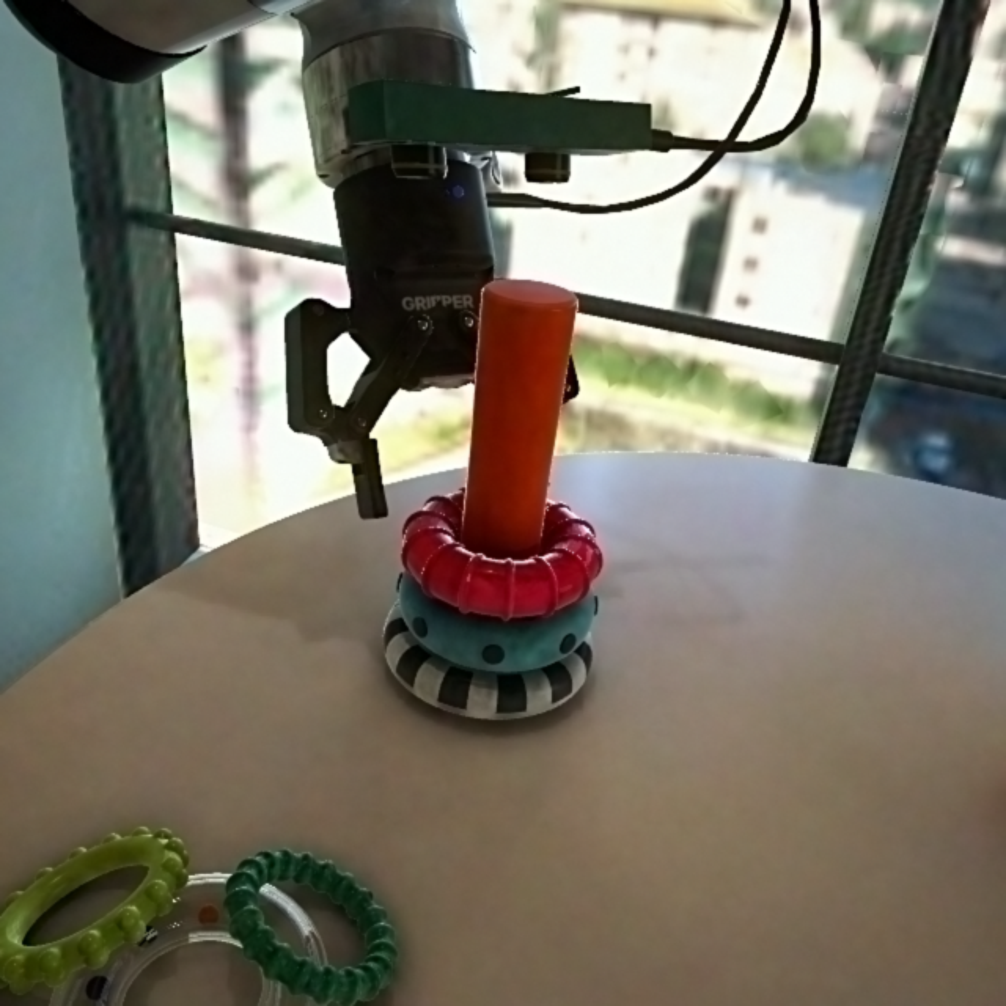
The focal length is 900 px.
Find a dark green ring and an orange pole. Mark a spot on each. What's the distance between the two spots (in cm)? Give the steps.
Dark green ring: at (323, 881), depth: about 32.5 cm
Orange pole: at (527, 387), depth: about 37.4 cm
Gap across the image: about 19.8 cm
Depth gap = 37.4 - 32.5 = 4.9 cm
Distance = sqrt(gap across the image^2 + depth gap^2) = sqrt(19.8^2 + 4.9^2) = 20.4 cm
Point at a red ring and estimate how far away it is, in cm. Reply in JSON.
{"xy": [436, 555], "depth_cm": 40.0}
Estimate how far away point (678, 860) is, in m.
0.366
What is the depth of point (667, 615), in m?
0.520
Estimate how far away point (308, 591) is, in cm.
50.3
